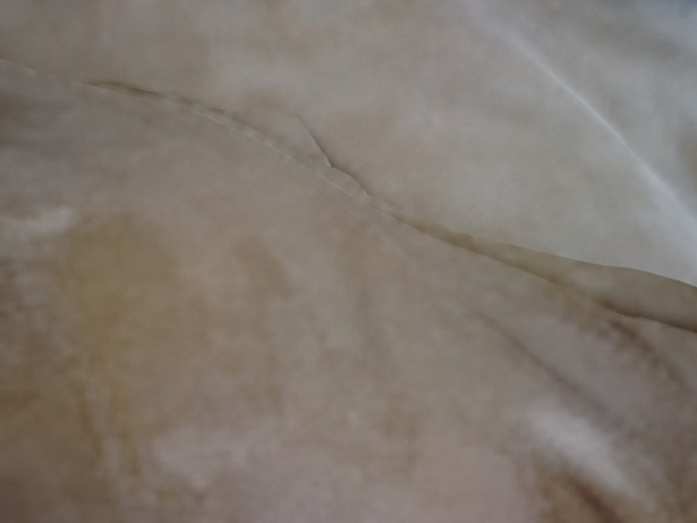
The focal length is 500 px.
Input: Identify the one closer to the camera: the point at (136, 514) or the point at (476, 102).
A) the point at (136, 514)
B) the point at (476, 102)
Output: A
Input: Depth estimate for the point at (665, 273), please.
A) 0.285 meters
B) 0.115 meters
C) 0.450 meters
D) 0.181 meters
Output: C
Input: Looking at this photo, what's the depth of the point at (547, 162)?
A) 0.190 meters
B) 0.483 meters
C) 0.303 meters
Output: B
Input: What's the z-distance of the point at (3, 165) from the camera?
A) 0.061 meters
B) 0.129 meters
C) 0.270 meters
D) 0.566 meters
Output: C
